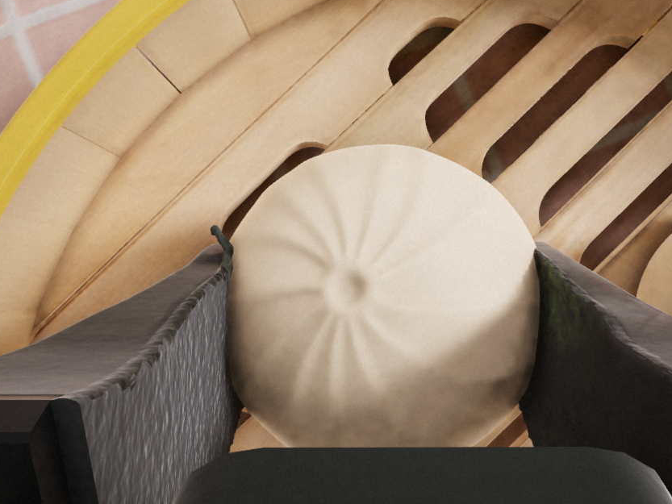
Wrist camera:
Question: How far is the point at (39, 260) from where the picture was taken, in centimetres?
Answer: The point at (39, 260) sits about 14.3 centimetres away.

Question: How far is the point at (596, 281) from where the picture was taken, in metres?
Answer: Maybe 0.095 metres.

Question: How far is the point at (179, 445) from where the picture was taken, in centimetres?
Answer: Somewhere near 8.2 centimetres.

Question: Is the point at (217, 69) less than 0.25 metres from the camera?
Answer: Yep.

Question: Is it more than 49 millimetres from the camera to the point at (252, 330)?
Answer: Yep.

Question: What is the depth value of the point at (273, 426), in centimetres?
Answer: Roughly 10.7 centimetres from the viewpoint.

